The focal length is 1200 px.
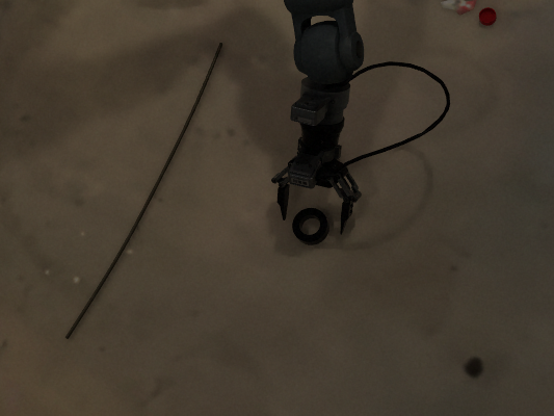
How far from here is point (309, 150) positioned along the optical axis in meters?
1.851

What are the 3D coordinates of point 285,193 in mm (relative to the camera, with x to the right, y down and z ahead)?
(13, -22, 1918)

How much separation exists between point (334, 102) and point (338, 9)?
0.458ft

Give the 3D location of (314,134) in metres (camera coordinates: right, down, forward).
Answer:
(0.057, -0.112, 1.825)

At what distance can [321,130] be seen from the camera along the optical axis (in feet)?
5.966

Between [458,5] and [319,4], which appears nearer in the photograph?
[319,4]

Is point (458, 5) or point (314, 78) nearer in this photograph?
point (314, 78)

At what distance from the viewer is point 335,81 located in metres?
1.788

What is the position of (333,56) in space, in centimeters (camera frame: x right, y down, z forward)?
(8.2, -22.1, 175.4)

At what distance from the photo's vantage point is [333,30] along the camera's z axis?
69.32 inches

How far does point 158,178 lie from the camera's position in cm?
203.9

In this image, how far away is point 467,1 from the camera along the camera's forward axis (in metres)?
2.012

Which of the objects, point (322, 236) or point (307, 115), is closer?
point (307, 115)

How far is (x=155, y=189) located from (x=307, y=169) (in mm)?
337

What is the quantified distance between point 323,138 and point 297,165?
0.058 meters

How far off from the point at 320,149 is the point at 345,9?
0.728 ft

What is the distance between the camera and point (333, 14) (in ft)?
5.759

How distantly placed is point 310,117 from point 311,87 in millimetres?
69

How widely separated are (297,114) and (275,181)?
0.180 metres

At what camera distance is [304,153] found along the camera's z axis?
1836mm

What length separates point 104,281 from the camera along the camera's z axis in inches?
78.90
